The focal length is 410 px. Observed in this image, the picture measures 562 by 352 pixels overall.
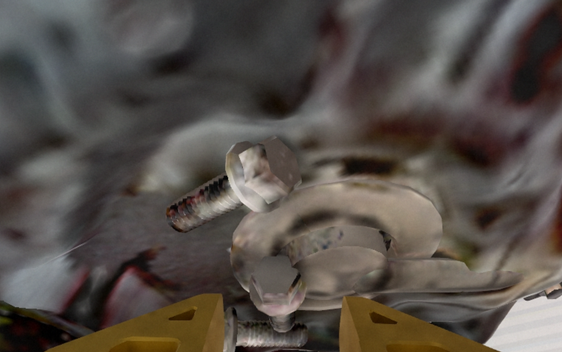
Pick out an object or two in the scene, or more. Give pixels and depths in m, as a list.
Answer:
- bolt [270, 278]: 0.091 m

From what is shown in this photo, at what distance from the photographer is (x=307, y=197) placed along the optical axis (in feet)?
0.274

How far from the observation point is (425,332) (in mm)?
74

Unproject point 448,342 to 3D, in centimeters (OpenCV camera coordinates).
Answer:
(2.9, 2.8, 7.0)

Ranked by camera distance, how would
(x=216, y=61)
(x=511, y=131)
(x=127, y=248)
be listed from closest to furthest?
(x=216, y=61), (x=511, y=131), (x=127, y=248)

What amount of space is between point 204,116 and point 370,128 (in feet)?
0.098

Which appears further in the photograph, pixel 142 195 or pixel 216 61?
pixel 142 195

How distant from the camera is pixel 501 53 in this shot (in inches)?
2.85

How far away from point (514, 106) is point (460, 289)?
0.051 meters

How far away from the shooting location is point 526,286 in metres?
0.113

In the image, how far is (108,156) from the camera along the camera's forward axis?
0.227ft

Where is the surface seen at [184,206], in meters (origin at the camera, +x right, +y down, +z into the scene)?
(-0.019, 0.006, 0.079)

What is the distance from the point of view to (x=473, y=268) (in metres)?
0.101

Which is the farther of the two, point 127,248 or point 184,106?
point 127,248

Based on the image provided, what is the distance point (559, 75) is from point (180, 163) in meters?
0.072

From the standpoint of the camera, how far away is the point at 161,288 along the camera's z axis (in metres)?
0.110

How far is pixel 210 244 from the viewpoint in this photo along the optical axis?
98 millimetres

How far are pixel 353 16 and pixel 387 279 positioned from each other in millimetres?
60
